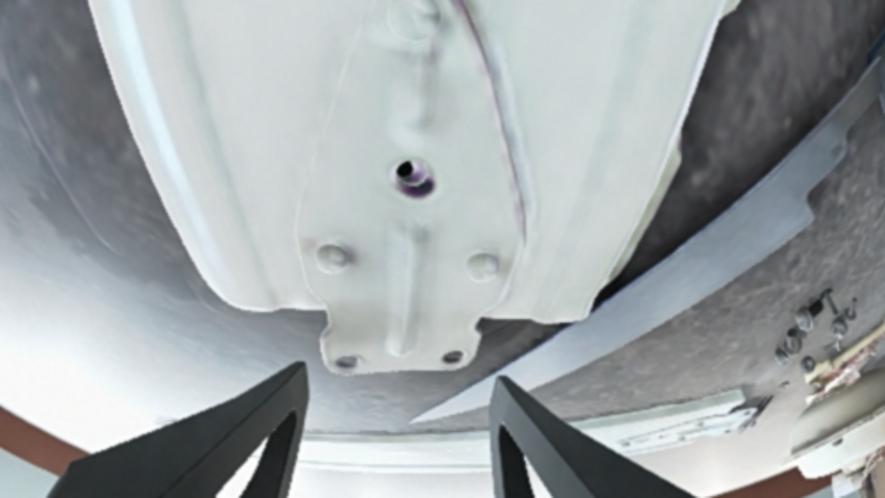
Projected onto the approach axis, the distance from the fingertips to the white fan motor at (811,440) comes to 0.039 m.
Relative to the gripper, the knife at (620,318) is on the right.
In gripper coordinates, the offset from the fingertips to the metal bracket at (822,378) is 0.306 m to the right, 0.058 m down and 0.038 m forward.
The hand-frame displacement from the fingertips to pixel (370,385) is 0.015 m to the left, 0.036 m down and 0.041 m forward.
